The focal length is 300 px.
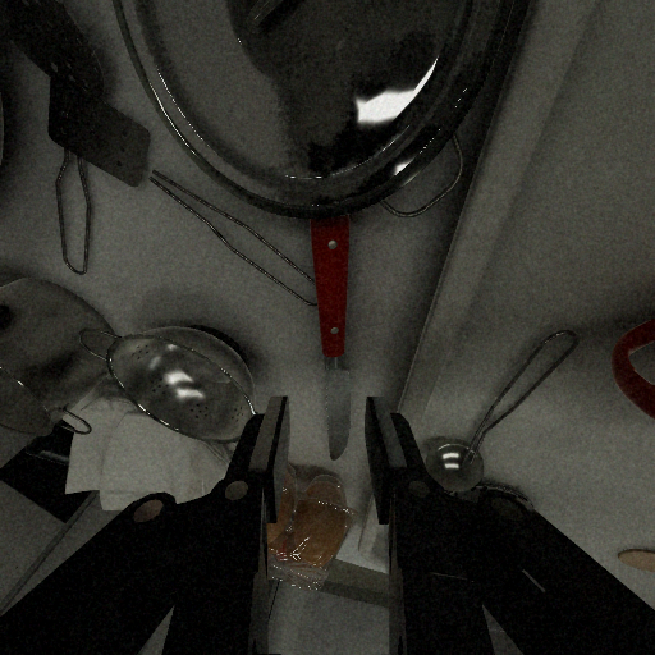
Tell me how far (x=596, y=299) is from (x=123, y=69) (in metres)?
0.225

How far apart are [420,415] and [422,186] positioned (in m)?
0.117

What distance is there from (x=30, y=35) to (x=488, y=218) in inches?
7.58

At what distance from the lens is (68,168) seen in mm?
156

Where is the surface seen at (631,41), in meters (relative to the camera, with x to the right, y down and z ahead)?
(0.089, -0.084, 0.087)

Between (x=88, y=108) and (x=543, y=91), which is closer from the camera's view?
(x=543, y=91)

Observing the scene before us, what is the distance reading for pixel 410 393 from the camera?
15.8 cm

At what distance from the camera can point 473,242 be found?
0.348 feet

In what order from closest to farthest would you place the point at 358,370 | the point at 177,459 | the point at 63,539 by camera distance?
the point at 358,370, the point at 177,459, the point at 63,539

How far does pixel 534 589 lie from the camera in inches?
2.74

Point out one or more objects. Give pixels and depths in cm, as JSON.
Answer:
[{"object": "red mug", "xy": [622, 365], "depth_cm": 10.8}, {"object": "small spatula", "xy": [115, 126], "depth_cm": 13.4}, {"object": "small steel bowl", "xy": [219, 397], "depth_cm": 22.7}, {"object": "knife", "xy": [338, 386], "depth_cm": 20.1}, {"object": "small steel utensil", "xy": [452, 475], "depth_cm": 21.2}]

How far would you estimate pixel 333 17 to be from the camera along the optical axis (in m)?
0.072

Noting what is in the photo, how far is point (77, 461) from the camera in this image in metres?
0.286

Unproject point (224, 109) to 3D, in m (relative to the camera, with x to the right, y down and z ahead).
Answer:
(-0.031, -0.066, 0.090)

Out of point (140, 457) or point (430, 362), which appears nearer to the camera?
point (430, 362)

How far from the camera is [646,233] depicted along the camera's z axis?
114mm

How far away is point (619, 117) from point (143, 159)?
0.187 meters

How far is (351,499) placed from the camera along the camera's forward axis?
303mm
